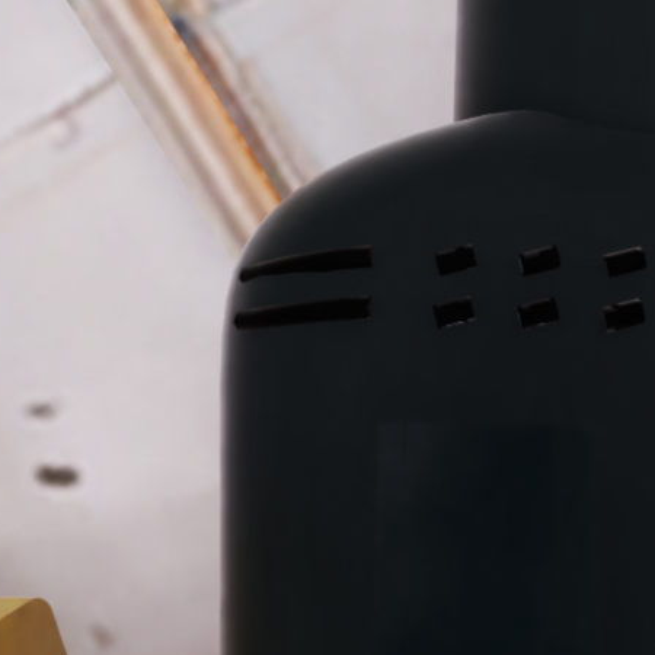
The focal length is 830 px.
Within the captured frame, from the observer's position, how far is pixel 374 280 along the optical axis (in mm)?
84

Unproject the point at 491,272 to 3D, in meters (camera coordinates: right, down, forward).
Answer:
(0.016, -0.005, 0.081)

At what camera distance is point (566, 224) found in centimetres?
8.1

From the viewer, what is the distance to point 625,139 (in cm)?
8.5

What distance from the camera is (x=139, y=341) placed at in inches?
7.40

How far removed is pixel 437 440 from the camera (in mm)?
80

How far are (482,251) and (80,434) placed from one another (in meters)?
0.128

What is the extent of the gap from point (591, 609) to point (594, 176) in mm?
42

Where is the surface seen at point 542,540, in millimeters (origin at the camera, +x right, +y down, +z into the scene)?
(21, 20, 76)

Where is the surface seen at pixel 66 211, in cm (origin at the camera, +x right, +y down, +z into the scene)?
(-5.3, -2.2, 19.3)

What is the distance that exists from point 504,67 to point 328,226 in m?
0.027

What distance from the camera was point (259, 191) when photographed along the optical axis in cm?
14.4

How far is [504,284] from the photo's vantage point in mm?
80

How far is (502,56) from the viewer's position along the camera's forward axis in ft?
0.312

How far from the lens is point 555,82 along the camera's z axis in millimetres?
90
